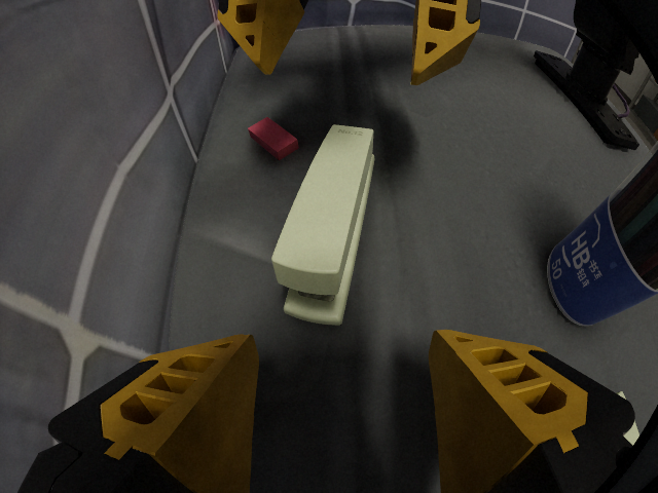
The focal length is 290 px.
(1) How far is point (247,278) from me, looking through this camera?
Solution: 6.3 in from the camera.
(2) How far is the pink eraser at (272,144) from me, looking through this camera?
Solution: 7.8 in from the camera.
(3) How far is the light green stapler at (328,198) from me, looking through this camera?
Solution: 4.9 in from the camera.
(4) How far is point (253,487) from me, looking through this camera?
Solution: 4.2 in from the camera.
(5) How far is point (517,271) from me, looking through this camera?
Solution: 6.0 in from the camera.
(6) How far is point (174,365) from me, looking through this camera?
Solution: 2.5 in from the camera.
